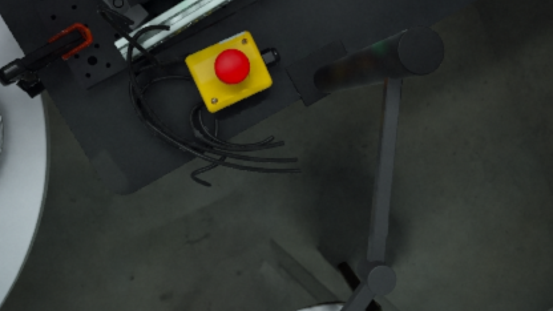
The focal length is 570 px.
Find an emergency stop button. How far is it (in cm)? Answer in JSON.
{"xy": [227, 61], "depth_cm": 60.4}
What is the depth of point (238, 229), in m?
1.628
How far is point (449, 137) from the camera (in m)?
1.753
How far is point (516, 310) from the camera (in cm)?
179.8
